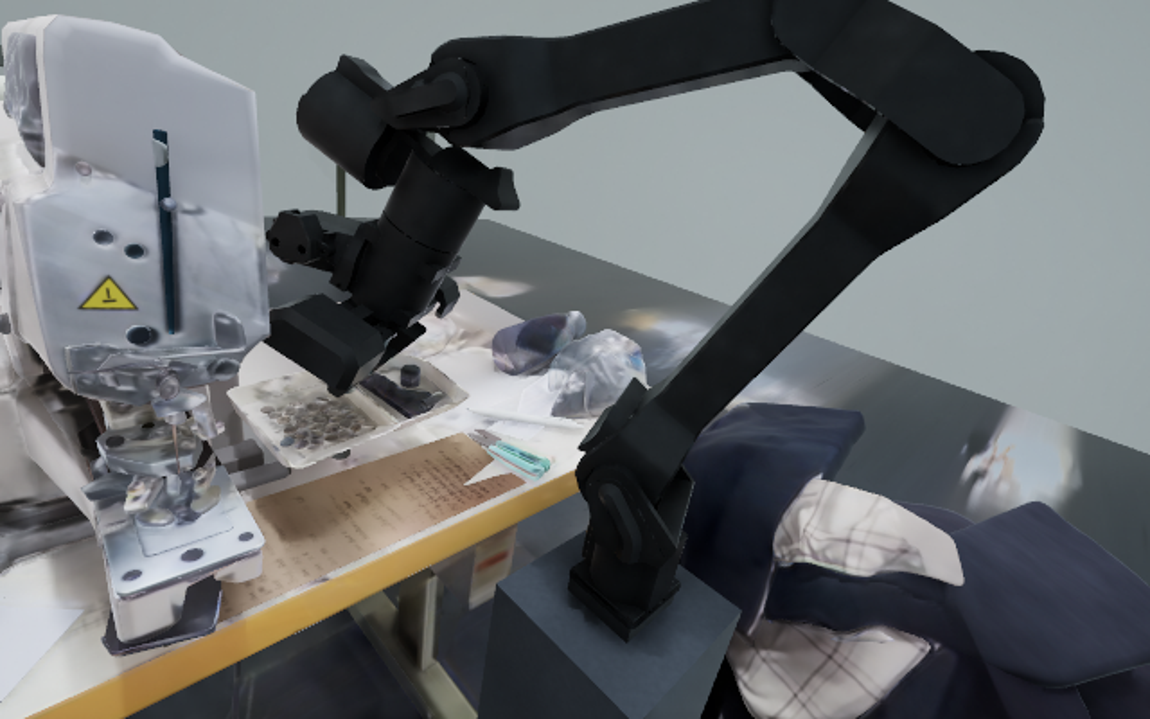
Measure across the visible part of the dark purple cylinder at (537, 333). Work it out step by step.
Real size: about 6.5 cm
Endpoints: (532, 318), (546, 360)
Size in pixels = sqrt((546 - 532)^2 + (360 - 318)^2) = 44 px
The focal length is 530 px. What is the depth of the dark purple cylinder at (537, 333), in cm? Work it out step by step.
Distance = focal length * real size / size in pixels = 530 * 6.5 / 44 = 78.3 cm
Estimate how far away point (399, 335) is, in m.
0.42
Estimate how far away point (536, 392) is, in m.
0.71
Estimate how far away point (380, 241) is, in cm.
35.7
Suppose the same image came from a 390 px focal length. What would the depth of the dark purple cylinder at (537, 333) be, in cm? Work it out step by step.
Distance = focal length * real size / size in pixels = 390 * 6.5 / 44 = 57.6 cm
